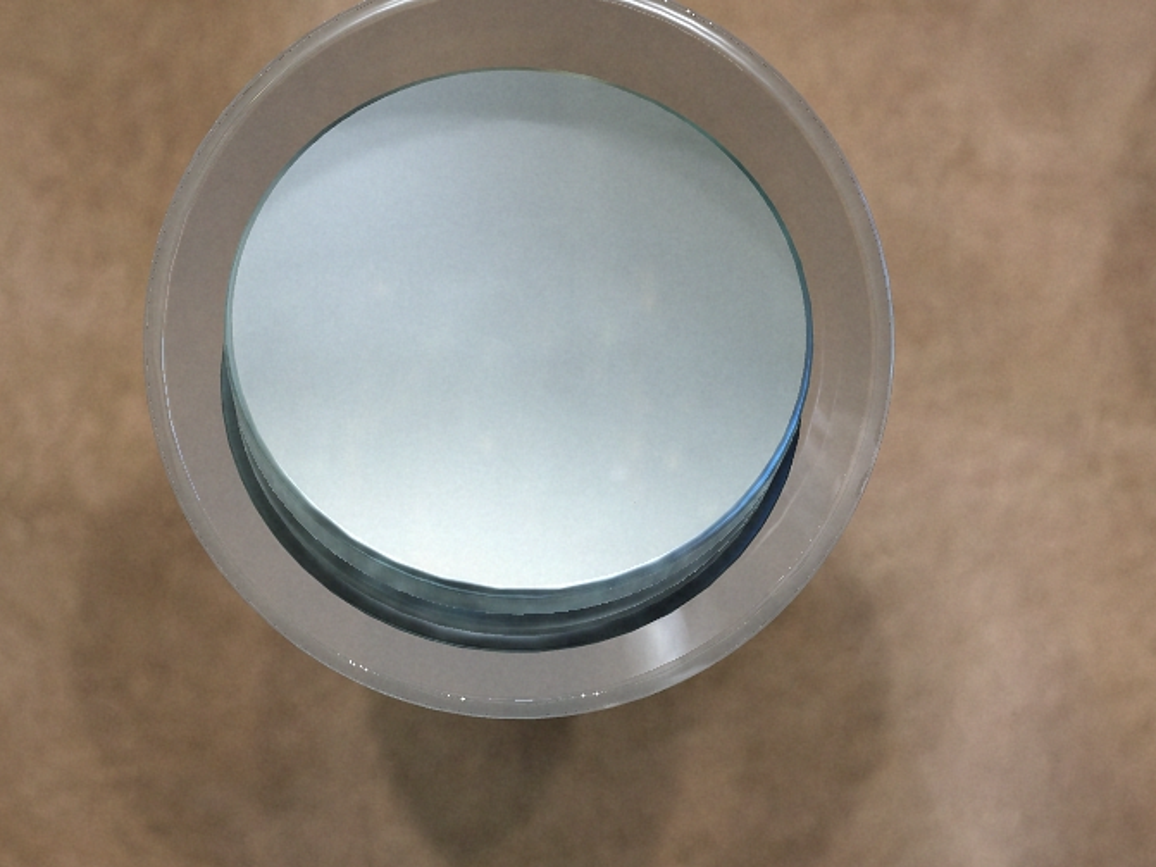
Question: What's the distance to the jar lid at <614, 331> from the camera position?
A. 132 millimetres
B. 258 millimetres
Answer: A

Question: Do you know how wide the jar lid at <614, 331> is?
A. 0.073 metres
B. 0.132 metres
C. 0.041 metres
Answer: C

